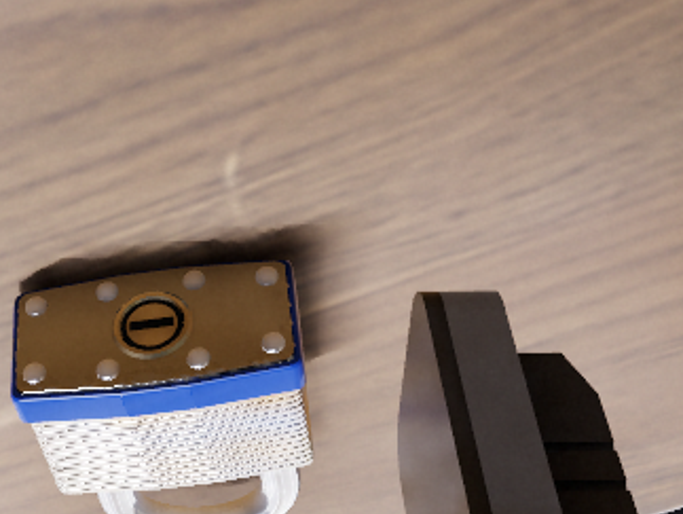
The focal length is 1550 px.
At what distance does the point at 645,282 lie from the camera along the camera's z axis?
0.989 ft

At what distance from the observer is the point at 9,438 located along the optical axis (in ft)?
1.047

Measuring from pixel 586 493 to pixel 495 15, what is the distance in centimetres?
13.8

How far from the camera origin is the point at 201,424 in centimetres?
27.8

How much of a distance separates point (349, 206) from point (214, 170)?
26 mm

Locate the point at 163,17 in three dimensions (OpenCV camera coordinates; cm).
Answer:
(-2.8, -3.7, 24.0)

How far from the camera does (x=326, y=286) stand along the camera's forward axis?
0.960ft

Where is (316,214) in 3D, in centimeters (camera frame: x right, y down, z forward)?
(-0.5, -0.8, 27.7)

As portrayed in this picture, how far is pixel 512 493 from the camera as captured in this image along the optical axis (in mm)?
115

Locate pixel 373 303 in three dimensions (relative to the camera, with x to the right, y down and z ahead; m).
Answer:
(0.006, 0.009, 0.298)

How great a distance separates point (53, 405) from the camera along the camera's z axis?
0.880ft

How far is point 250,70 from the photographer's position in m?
0.250

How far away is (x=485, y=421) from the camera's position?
0.395 feet

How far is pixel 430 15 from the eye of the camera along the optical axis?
0.246 m
